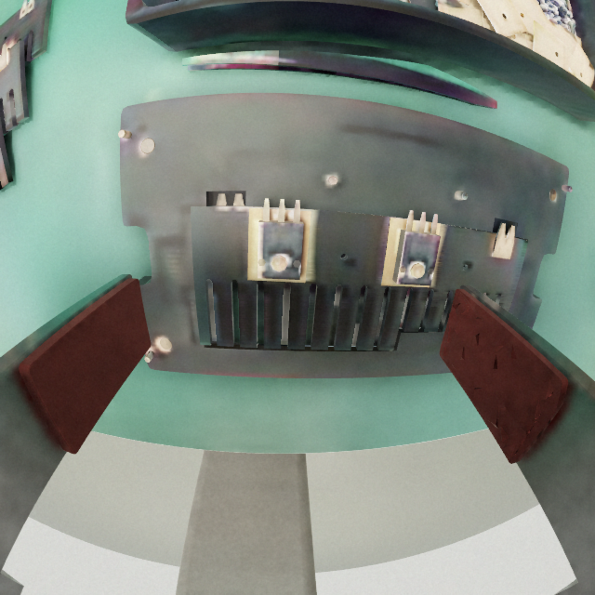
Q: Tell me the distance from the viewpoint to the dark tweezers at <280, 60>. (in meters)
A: 0.084
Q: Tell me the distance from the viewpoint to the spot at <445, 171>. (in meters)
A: 0.098
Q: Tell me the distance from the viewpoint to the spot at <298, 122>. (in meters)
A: 0.090
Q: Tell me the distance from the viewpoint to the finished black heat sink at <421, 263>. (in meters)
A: 0.107
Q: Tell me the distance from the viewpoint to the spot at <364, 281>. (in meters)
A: 0.115
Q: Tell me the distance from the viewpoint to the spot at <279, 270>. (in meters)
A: 0.103
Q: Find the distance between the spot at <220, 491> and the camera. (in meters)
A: 0.284
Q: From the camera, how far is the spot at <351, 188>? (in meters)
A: 0.101
